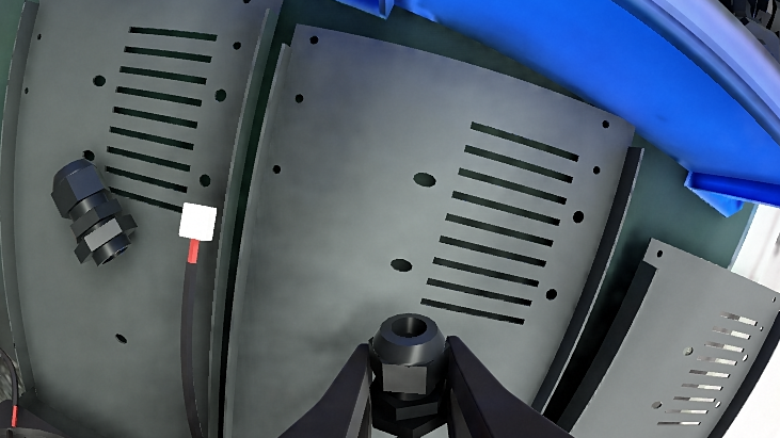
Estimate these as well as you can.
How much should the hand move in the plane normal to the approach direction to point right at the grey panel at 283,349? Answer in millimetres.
Left 41 millimetres; down 13 millimetres
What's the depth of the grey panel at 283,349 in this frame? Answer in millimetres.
Around 129 millimetres
